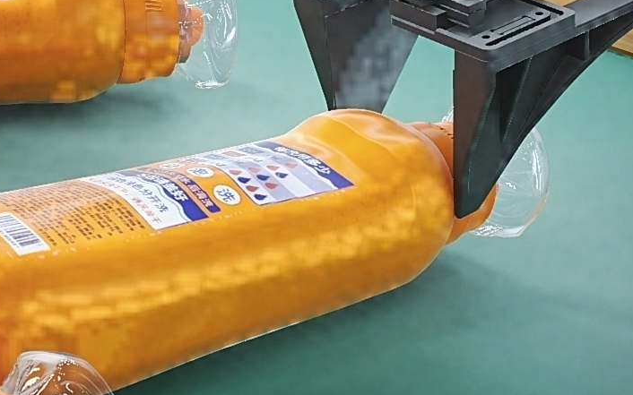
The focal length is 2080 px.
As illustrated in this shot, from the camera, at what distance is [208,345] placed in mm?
787

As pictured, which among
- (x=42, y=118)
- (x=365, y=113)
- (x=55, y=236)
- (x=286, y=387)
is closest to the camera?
(x=55, y=236)

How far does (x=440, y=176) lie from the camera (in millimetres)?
857

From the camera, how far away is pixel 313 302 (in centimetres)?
81.9

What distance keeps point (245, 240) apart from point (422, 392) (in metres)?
0.09

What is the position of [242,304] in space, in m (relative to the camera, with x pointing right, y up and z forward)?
(-0.028, -0.041, 0.789)

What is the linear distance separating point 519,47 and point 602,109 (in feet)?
0.89

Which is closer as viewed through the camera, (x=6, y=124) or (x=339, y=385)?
(x=339, y=385)

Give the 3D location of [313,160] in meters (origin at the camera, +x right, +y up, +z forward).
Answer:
(-0.001, 0.015, 0.843)

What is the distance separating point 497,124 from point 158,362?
18.5 cm

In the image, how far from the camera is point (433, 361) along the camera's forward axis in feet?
2.74

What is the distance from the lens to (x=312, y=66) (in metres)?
1.10

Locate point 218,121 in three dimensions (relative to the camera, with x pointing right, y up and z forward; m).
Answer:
(-0.048, 0.037, 1.022)

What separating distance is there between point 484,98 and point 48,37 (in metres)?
0.24

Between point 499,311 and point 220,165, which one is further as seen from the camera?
point 499,311

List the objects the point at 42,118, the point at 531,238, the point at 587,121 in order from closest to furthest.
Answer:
1. the point at 531,238
2. the point at 42,118
3. the point at 587,121

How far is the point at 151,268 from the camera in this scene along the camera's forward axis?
75.8 cm

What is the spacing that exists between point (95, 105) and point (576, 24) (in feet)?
0.92

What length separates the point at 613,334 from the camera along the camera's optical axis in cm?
87.0

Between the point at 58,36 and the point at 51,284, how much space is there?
266 millimetres

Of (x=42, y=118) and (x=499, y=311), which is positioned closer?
(x=499, y=311)

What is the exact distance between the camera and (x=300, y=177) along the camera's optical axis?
0.83 m

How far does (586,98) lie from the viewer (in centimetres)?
109.6
